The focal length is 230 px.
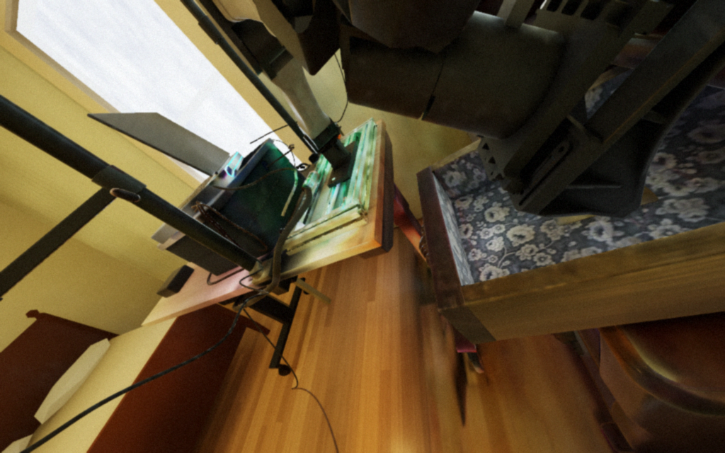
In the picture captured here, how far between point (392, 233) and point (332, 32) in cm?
43.7

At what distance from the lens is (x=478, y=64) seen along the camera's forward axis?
0.368 ft

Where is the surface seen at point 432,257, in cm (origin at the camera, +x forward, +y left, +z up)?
(18.7, -5.9, -2.6)

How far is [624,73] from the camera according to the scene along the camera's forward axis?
0.184m

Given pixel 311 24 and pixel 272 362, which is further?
pixel 272 362

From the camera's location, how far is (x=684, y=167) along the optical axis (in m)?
0.165

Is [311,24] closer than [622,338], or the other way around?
[311,24]

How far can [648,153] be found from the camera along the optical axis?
4.55 inches

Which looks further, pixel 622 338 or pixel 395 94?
pixel 622 338

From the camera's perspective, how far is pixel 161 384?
1220 millimetres

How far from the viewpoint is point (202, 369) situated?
54.44 inches

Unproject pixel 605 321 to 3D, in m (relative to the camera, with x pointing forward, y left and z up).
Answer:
(0.149, -0.161, -0.063)

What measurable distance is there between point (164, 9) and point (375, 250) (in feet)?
4.517

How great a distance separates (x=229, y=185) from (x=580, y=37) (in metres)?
0.672

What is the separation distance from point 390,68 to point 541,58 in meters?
0.074

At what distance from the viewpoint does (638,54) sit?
15.1 cm

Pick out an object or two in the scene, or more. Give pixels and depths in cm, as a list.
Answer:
- flat grey panel [180,148]: 60.4 cm

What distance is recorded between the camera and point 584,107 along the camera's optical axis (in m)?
0.165
